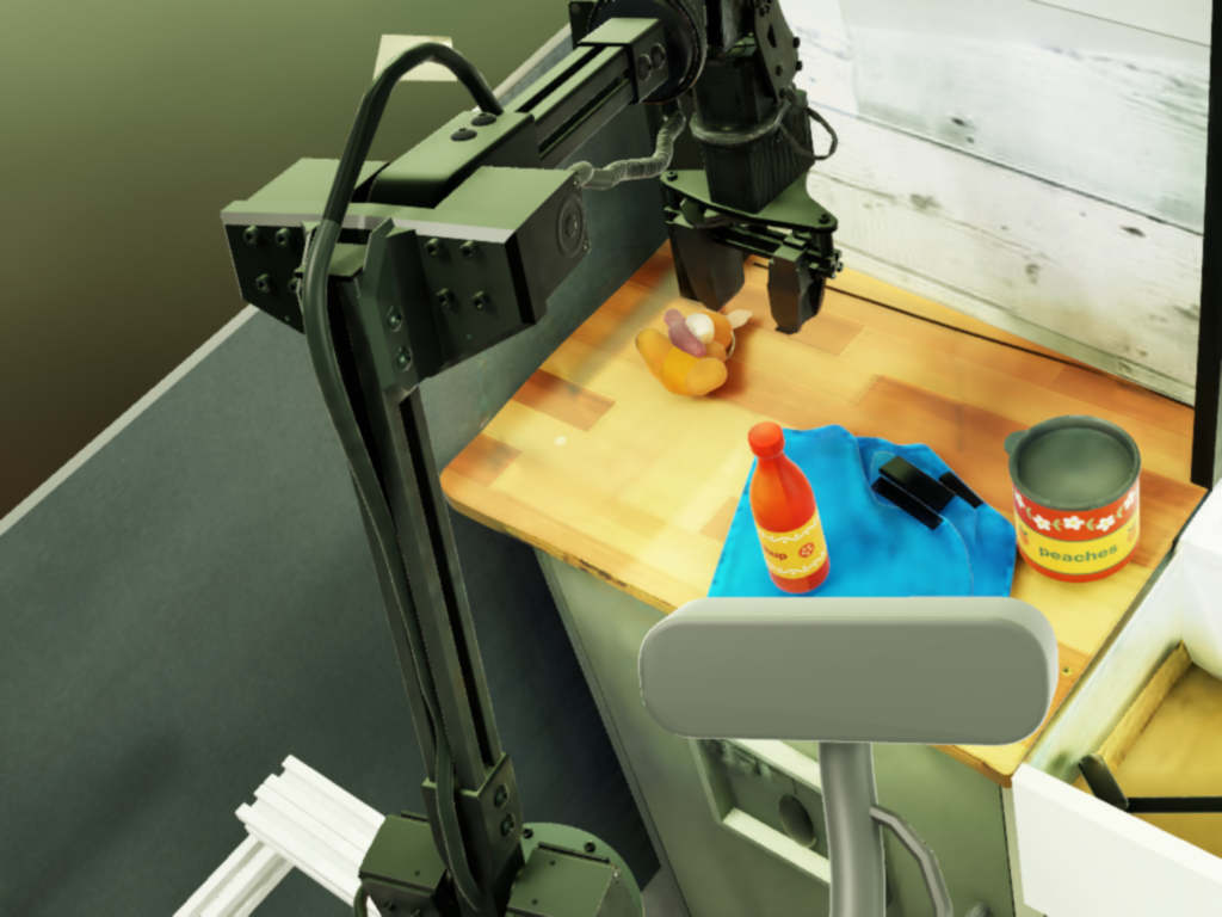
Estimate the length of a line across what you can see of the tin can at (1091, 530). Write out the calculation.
Real size ≈ 5.9 cm
Endpoints: (1016, 533), (1139, 529)
Size in the image = √((1139 - 1016)² + (533 - 529)²) = 123 px
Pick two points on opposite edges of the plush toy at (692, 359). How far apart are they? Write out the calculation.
Real size ≈ 4.9 cm
Endpoints: (691, 396), (694, 313)
Size in the image = √((694 - 691)² + (396 - 313)²) = 83 px
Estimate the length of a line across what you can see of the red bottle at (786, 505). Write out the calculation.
Real size ≈ 3.1 cm
Endpoints: (753, 514), (814, 499)
Size in the image = √((814 - 753)² + (514 - 499)²) = 63 px
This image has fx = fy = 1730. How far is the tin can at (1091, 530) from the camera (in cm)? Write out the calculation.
Distance = focal length × real size / size in the image = 1730 × 5.9 / 123 = 83.0 cm
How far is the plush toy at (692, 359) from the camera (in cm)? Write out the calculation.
Distance = focal length × real size / size in the image = 1730 × 4.9 / 83 = 102.1 cm
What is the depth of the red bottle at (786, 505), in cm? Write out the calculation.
Distance = focal length × real size / size in the image = 1730 × 3.1 / 63 = 85.1 cm
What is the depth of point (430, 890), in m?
0.637
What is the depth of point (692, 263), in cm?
84.4
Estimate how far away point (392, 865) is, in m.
0.648
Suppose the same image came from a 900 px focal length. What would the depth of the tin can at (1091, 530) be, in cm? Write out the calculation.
Distance = focal length × real size / size in the image = 900 × 5.9 / 123 = 43.2 cm
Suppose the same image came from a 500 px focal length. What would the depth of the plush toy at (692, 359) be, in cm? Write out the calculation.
Distance = focal length × real size / size in the image = 500 × 4.9 / 83 = 29.5 cm
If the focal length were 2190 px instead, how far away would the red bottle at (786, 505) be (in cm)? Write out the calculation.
Distance = focal length × real size / size in the image = 2190 × 3.1 / 63 = 107.8 cm
